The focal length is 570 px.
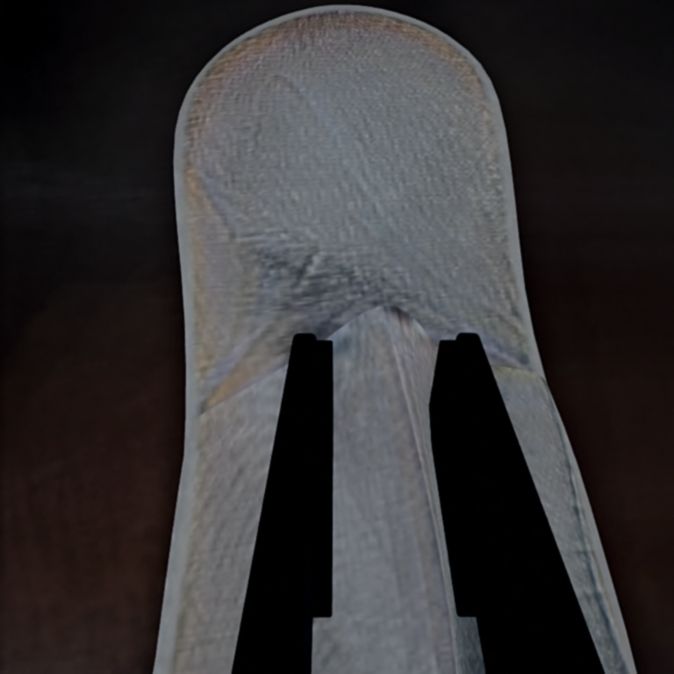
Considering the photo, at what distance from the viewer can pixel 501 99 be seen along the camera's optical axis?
0.233 meters

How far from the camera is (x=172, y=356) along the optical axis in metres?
0.179

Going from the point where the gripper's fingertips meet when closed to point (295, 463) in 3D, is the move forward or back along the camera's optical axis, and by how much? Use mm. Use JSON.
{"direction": "back", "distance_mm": 29}

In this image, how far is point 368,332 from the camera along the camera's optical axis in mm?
108

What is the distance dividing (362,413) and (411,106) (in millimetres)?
140

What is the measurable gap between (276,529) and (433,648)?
0.153 ft

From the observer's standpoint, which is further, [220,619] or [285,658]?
[220,619]

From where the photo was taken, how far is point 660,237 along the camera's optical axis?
8.00 inches

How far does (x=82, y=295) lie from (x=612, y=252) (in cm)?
18.1

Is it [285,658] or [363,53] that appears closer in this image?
[285,658]

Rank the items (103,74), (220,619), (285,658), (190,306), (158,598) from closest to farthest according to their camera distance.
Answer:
(285,658)
(220,619)
(158,598)
(190,306)
(103,74)

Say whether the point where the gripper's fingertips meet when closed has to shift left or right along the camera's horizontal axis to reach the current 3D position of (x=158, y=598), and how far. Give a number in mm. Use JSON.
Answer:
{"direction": "left", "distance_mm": 55}

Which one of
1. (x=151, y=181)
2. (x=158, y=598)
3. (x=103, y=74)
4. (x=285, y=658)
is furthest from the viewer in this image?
(x=103, y=74)

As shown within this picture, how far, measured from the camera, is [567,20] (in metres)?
0.256

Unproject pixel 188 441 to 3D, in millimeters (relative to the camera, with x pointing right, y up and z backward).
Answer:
(-39, -28, -151)

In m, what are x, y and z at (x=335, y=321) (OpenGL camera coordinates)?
(0.000, 0.004, -0.167)

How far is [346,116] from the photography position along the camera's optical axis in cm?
20.5

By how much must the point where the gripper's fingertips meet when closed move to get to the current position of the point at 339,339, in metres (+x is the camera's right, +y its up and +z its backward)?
(-0.009, 0.008, -0.002)

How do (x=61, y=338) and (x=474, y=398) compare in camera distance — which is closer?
(x=474, y=398)

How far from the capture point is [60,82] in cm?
23.2

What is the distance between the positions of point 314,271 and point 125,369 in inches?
2.60

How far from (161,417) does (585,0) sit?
26.2 centimetres

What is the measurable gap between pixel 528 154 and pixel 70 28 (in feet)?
0.661

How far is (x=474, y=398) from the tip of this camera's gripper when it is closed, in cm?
2.4

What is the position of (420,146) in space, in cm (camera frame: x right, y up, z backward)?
(2.9, 6.6, -19.8)

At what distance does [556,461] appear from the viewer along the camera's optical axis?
143mm

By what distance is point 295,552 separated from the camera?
73mm
